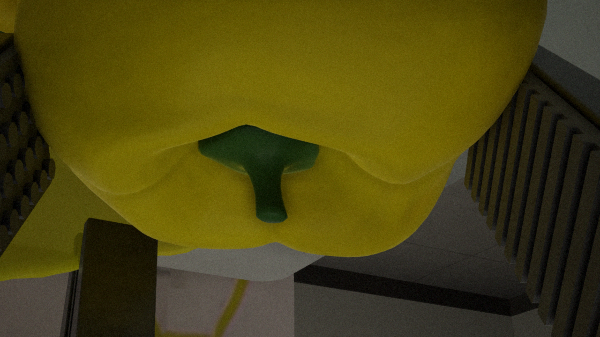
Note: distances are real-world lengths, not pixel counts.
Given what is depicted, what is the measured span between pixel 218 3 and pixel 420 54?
0.072ft

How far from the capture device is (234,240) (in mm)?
111

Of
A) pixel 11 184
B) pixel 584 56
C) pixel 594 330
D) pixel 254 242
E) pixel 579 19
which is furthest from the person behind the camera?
pixel 584 56

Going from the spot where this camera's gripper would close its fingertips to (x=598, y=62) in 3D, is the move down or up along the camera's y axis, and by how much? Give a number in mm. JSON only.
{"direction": "up", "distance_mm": 38}

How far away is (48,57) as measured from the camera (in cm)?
8.3

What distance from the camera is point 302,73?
0.074 m

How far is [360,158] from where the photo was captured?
8.3 cm

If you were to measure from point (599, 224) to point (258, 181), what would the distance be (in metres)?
0.046

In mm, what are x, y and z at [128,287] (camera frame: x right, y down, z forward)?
(-53, 37, 213)

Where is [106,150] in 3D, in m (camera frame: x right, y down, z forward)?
(-0.023, -0.002, 0.082)

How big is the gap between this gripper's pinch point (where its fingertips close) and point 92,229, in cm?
13.0

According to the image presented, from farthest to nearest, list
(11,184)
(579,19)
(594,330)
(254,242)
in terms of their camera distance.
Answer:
(579,19) > (254,242) > (11,184) > (594,330)

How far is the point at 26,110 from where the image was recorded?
0.092m

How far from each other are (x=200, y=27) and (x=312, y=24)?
1.2 centimetres

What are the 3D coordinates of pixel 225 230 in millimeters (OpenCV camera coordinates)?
(-12, 10, 110)

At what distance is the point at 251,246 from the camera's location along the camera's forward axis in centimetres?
11.4

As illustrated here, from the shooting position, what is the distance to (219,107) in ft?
0.257

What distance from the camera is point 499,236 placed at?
9.0 cm

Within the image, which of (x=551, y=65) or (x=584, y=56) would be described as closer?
(x=551, y=65)

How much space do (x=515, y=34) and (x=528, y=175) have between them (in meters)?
0.017

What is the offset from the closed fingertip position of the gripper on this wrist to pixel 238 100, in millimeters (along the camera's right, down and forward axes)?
(-1, 2, -28)

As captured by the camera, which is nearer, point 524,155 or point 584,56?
point 524,155

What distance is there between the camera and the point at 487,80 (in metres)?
0.076

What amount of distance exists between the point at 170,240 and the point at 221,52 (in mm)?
45

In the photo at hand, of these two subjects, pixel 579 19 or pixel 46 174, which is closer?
pixel 46 174

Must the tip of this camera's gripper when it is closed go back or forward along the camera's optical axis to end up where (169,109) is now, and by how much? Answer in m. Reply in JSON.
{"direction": "back", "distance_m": 0.027}
